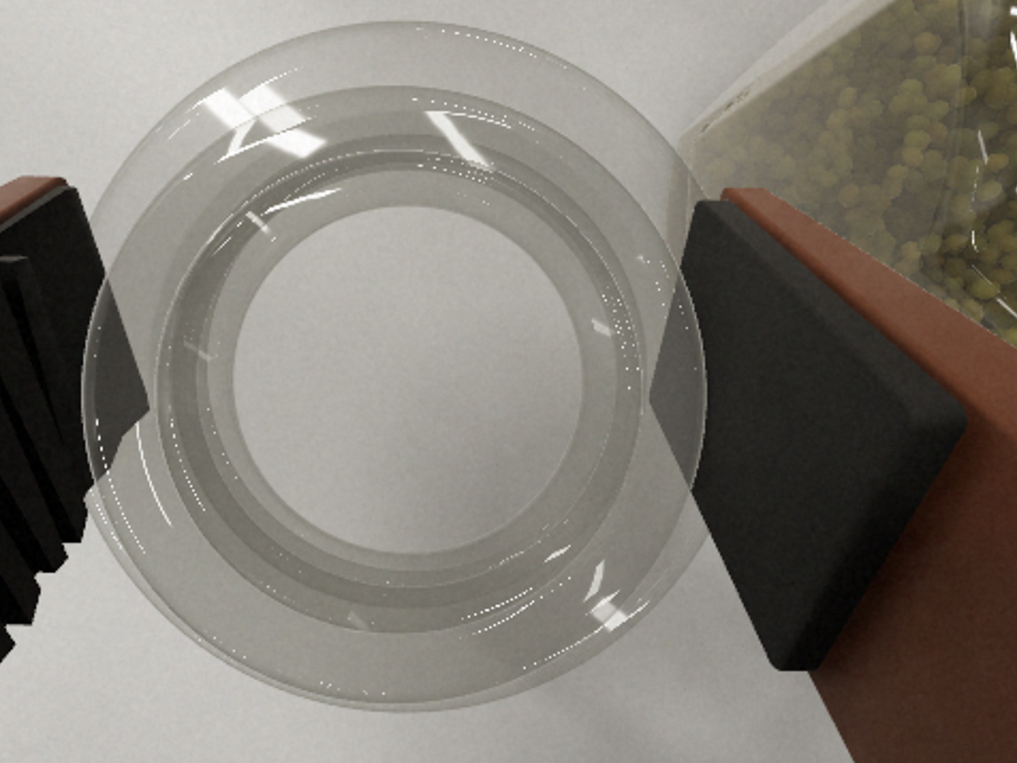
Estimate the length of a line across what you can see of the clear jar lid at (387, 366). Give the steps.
Actual span ≈ 5.6 cm
Opposite edges: (83, 368), (704, 364)
Span in the image = sqrt((704 - 83)^2 + (368 - 364)^2) = 621 px
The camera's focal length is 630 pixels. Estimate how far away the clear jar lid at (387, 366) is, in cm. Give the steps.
Distance from the camera = focal length * actual span / span in the image = 630 * 5.6 / 621 = 5.7 cm
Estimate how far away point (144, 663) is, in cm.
21.1
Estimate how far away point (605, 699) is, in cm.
21.9
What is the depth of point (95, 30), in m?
0.196
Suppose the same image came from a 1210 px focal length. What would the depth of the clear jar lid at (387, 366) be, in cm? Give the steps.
Distance from the camera = focal length * actual span / span in the image = 1210 * 5.6 / 621 = 10.9 cm
